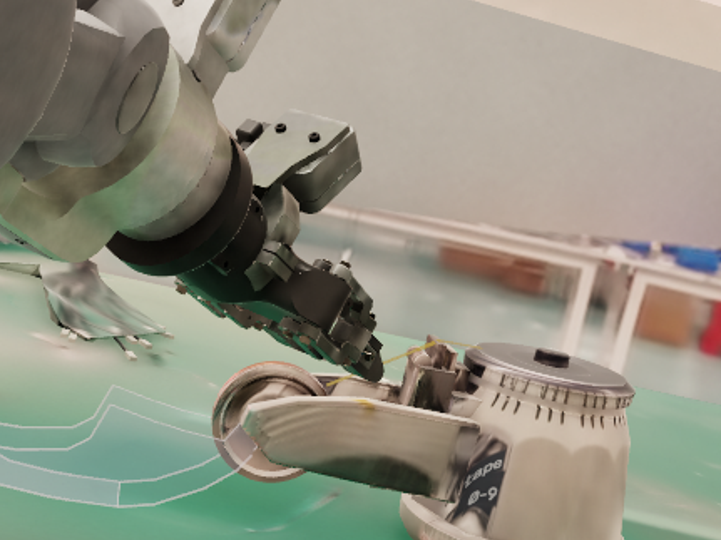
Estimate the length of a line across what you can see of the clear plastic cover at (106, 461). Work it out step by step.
Actual size: about 8.5 cm
Opposite edges: (100, 506), (117, 386)
Apparent size = sqrt((117 - 100)^2 + (506 - 386)^2) = 121 px
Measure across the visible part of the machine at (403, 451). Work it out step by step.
Actual size: about 26.0 cm
Opposite edges: (246, 432), (625, 479)
Apparent size = sqrt((625 - 246)^2 + (479 - 432)^2) = 382 px
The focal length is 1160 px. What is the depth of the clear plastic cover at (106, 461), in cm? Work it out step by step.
Distance = focal length * actual size / apparent size = 1160 * 8.5 / 121 = 81.5 cm
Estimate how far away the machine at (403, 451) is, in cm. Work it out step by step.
Distance = focal length * actual size / apparent size = 1160 * 26.0 / 382 = 79.0 cm
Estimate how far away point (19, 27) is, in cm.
27.7
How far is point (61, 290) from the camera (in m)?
1.35
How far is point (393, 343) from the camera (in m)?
1.52
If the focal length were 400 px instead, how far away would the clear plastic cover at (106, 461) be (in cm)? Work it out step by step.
Distance = focal length * actual size / apparent size = 400 * 8.5 / 121 = 28.1 cm
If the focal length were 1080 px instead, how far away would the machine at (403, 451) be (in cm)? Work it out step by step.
Distance = focal length * actual size / apparent size = 1080 * 26.0 / 382 = 73.5 cm
